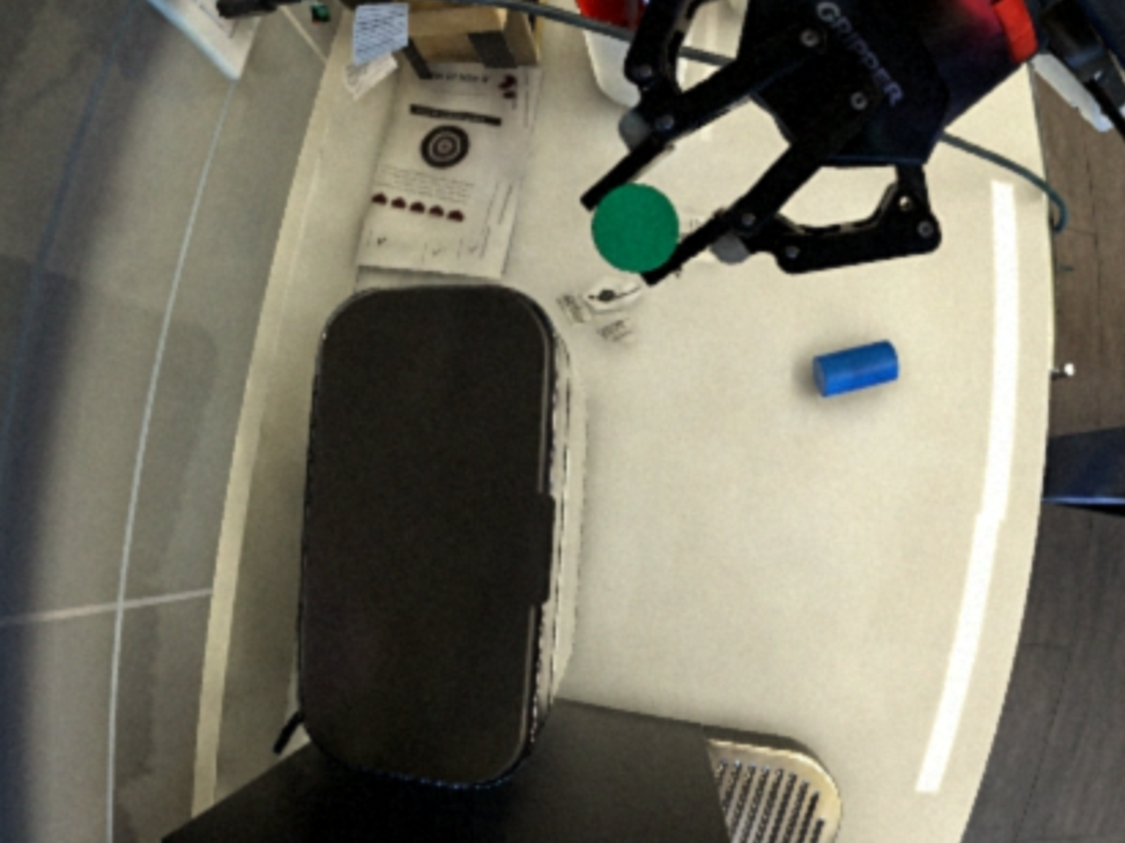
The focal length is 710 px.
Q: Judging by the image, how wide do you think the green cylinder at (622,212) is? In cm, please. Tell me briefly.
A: About 3.0 centimetres, judging by the image.
